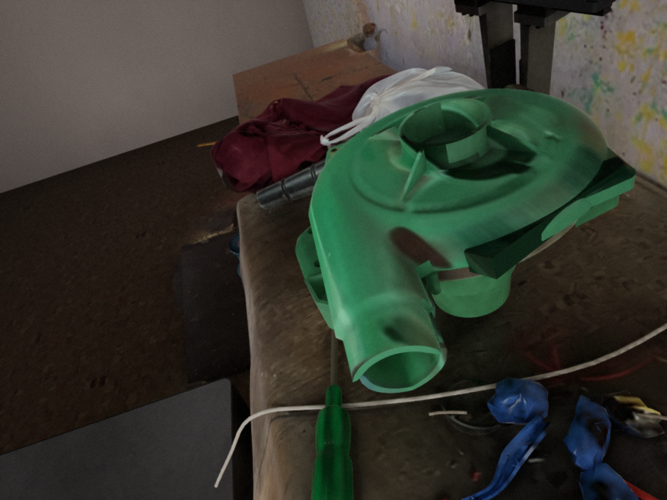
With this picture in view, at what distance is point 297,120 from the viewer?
62.2 centimetres

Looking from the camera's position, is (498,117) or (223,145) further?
(223,145)

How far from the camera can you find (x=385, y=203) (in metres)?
0.227

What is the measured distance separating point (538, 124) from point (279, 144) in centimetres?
35.8

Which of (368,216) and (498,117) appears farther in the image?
(498,117)

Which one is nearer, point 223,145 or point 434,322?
point 434,322

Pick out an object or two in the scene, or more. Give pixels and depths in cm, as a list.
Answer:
- green handled screwdriver (336,447): 24.5 cm
- long white wire (639,342): 26.1 cm
- green blower cover (492,158): 22.3 cm
- crumpled blue tape (598,484): 20.3 cm

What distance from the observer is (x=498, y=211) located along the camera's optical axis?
0.652ft

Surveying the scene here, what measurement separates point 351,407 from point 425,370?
10.8 centimetres

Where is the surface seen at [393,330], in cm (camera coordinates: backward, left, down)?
(-17.1, -2.3, 3.1)

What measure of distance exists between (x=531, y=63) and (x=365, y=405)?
0.266 metres

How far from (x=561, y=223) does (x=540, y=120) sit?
6.7cm

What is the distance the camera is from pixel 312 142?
547 mm

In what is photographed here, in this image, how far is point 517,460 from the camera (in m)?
0.225

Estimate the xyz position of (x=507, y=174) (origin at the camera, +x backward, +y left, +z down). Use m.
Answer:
(-0.210, -0.083, -0.036)

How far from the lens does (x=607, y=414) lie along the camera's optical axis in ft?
0.748

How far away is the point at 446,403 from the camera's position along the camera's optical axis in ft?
0.877

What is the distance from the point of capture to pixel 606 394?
24.3 cm
